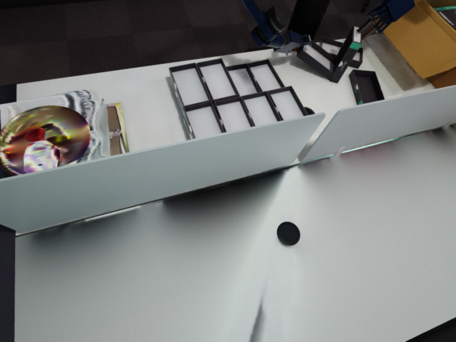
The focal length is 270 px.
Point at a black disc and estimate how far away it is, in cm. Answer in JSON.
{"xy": [287, 233], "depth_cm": 85.2}
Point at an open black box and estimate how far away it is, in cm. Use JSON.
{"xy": [259, 102], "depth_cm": 101.5}
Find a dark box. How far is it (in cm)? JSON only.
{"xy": [348, 52], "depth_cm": 105.9}
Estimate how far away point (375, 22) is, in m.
1.245
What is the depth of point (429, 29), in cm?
114.8
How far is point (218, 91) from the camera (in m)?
1.017
